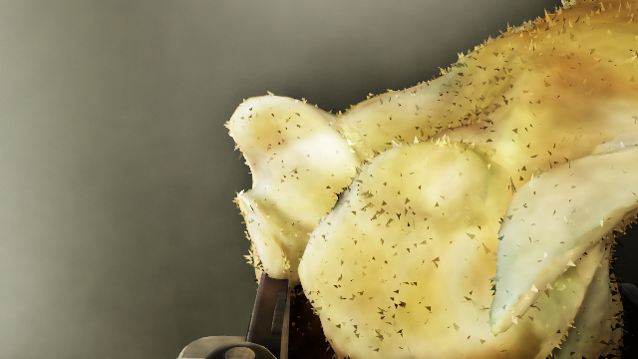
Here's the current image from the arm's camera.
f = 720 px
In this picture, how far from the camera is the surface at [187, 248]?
7.1in

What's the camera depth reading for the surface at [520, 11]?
6.5in

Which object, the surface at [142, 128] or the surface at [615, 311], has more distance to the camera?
the surface at [142, 128]

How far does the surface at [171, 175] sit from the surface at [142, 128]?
0.5in

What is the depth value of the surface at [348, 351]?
4.9in

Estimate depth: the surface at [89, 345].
7.4in

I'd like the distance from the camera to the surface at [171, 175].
6.9in

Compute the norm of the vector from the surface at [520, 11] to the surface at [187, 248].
3.9in

